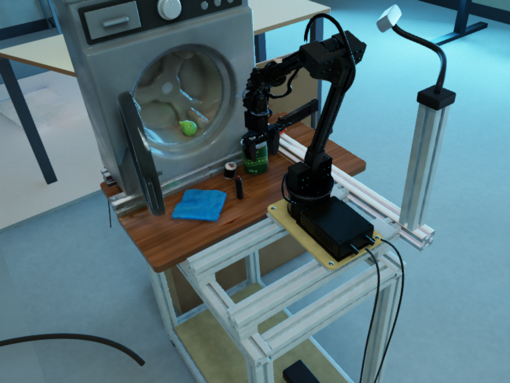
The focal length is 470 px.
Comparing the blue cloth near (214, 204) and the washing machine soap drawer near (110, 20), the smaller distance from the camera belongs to the washing machine soap drawer.
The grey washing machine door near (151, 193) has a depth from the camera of 78.5 cm.
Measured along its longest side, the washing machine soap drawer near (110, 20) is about 10.0 cm.
